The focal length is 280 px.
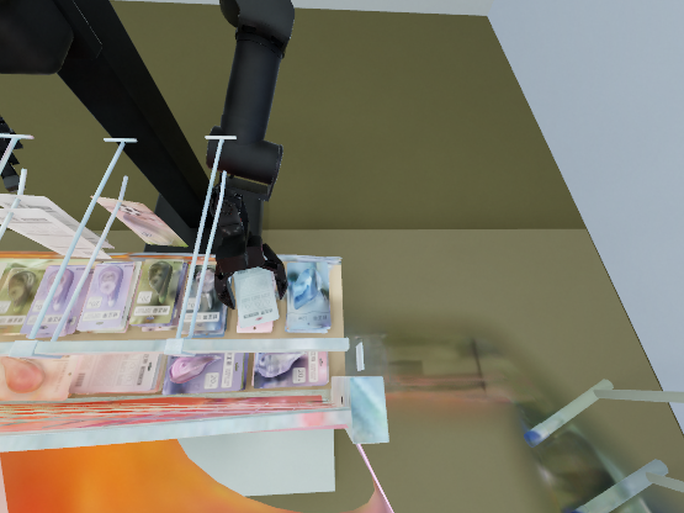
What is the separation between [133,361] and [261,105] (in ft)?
1.80

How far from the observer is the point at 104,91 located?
0.75m

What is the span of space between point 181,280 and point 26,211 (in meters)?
0.31

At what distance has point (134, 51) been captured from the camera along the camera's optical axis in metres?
0.80

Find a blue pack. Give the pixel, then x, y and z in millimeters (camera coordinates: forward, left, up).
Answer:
(313, 289), at (668, 80, -74)

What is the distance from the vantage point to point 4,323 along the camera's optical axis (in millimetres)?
601

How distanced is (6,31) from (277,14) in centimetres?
50.5

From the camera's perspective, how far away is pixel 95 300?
24.10 inches

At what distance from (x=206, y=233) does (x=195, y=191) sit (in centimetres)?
30.8

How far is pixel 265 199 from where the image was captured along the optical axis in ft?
1.67

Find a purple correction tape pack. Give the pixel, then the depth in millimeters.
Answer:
[110,311], 606 millimeters

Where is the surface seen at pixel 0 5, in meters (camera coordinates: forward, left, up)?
(0.435, 0.583, 0.422)

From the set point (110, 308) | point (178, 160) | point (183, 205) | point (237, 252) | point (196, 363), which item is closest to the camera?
point (237, 252)

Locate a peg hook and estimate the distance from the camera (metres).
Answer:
(67, 260), 0.328 metres

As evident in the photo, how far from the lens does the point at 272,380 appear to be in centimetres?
59.6

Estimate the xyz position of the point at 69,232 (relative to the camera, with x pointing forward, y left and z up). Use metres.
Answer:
(0.428, 0.435, 0.039)

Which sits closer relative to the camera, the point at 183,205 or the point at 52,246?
the point at 52,246

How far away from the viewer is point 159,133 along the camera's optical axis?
93.4cm

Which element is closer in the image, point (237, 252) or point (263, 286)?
point (237, 252)

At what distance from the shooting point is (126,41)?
2.497ft
